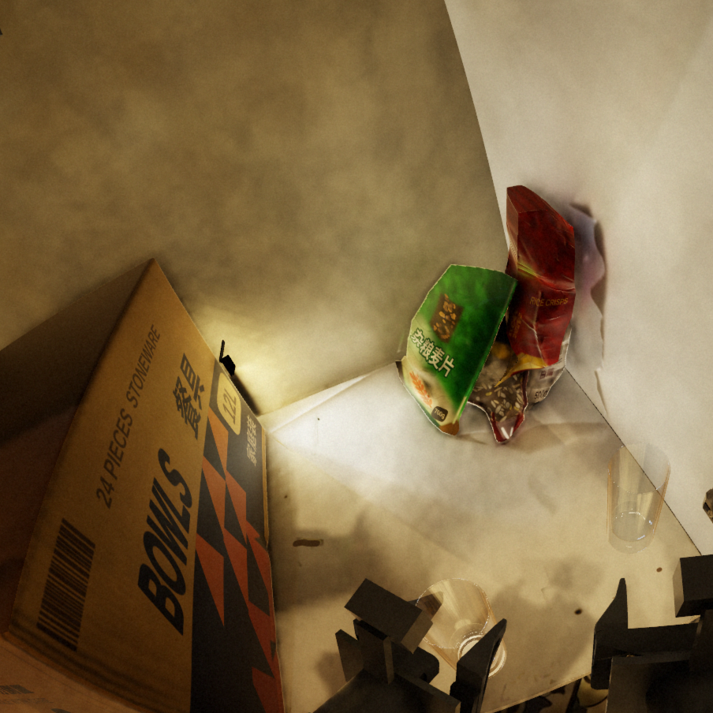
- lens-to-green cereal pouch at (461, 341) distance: 625 millimeters
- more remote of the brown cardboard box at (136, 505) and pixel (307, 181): pixel (307, 181)
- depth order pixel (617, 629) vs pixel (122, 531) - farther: pixel (122, 531)
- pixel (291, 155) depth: 608 millimeters
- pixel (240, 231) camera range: 657 millimeters
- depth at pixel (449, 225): 696 millimeters
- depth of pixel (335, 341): 783 millimeters
